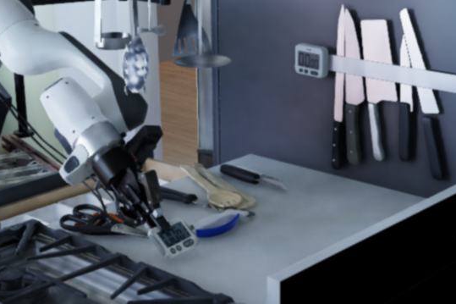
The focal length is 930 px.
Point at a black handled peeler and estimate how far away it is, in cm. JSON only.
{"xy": [250, 175], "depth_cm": 203.1}
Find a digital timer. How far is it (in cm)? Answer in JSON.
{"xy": [180, 237], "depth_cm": 166.5}
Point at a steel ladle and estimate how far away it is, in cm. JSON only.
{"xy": [105, 42], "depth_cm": 143.3}
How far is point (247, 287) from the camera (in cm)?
154.3
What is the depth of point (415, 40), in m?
1.85
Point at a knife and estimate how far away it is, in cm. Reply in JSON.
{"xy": [435, 157], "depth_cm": 186.9}
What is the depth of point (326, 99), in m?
2.06
